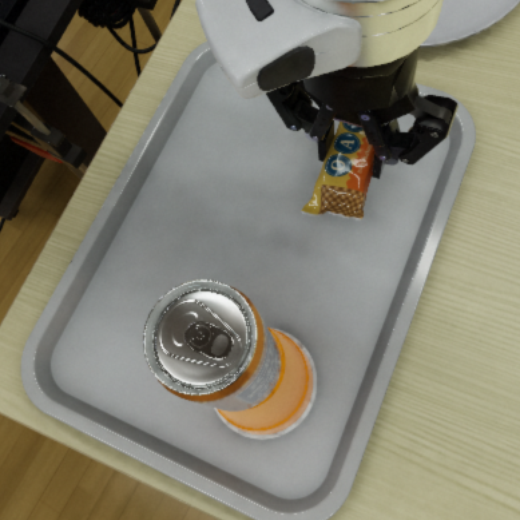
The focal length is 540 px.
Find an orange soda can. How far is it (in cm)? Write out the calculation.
Position in the image: (198, 360)
Edges: (194, 402), (233, 287)
Apparent size = √((233 − 194)² + (402 − 287)²) = 121 px
Actual size ≈ 5.5 cm
Distance from the camera = focal length × actual size ÷ apparent size = 540 × 5.5 ÷ 121 = 24.5 cm
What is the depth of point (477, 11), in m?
0.571
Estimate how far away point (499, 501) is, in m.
0.417
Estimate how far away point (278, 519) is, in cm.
41.4
